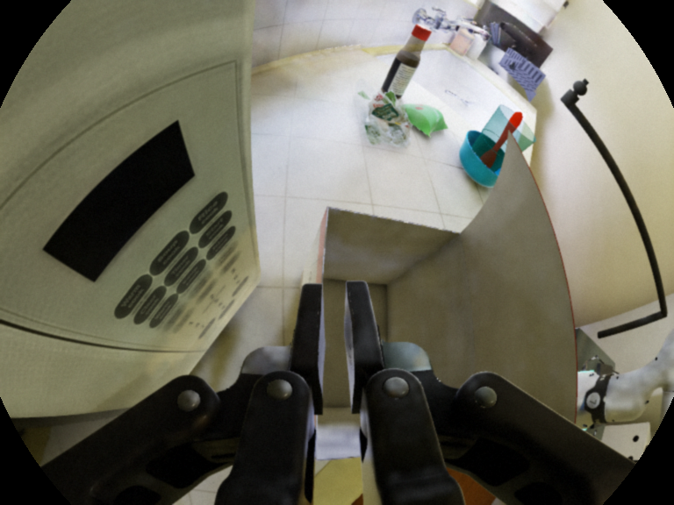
Question: Which is the far one, the green snack packet at <433, 116> or the crumpled clear plastic wrapper at <378, 106>?
Answer: green snack packet

Question: what depth is the soap dispenser at <462, 36> at
Report lengths in m.
Answer: 0.752

Question: Depth check: is the soy sauce bottle at <397, 83> in front of the spot at <381, 245> from the camera's point of view?
Answer: No

